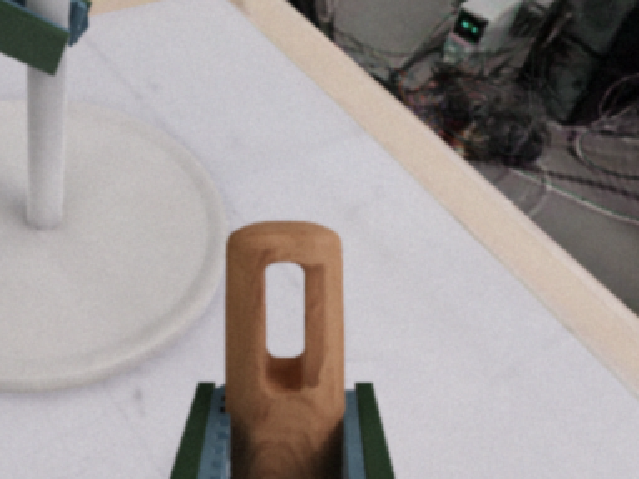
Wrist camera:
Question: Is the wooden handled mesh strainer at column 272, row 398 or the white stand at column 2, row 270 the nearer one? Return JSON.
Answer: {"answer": "wooden handled mesh strainer"}

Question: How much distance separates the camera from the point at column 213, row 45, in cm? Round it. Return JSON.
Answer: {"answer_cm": 62}

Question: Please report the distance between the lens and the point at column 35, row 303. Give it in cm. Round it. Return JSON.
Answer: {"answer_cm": 41}

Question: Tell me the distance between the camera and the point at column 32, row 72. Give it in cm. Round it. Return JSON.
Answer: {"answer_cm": 37}

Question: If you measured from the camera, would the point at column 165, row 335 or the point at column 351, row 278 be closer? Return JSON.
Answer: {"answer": "point at column 165, row 335"}

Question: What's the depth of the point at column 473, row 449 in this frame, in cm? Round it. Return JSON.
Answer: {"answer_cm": 43}

